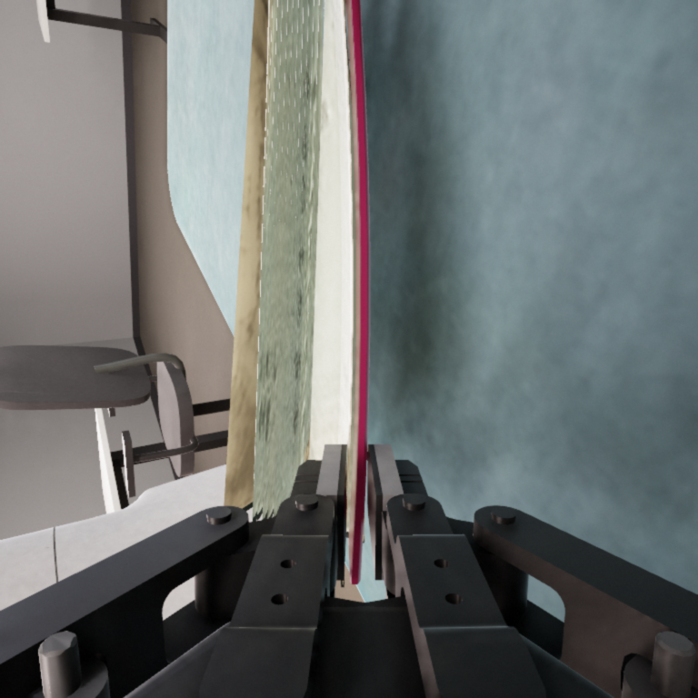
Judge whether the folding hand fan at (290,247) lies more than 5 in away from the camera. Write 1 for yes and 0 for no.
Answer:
1
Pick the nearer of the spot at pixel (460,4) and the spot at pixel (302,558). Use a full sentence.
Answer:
Between the spot at pixel (460,4) and the spot at pixel (302,558), the one closer to the camera is the spot at pixel (302,558).
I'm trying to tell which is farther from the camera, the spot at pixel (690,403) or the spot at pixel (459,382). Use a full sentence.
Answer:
Between the spot at pixel (690,403) and the spot at pixel (459,382), the one lying at greater depth is the spot at pixel (459,382).
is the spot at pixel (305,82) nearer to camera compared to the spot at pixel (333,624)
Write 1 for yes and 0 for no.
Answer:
0
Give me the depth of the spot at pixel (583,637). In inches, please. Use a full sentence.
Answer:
From where the picture was taken, the spot at pixel (583,637) is about 3.6 in away.
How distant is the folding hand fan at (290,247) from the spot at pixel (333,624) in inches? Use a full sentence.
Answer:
The real-world distance between the spot at pixel (333,624) and the folding hand fan at (290,247) is approximately 5.0 in.
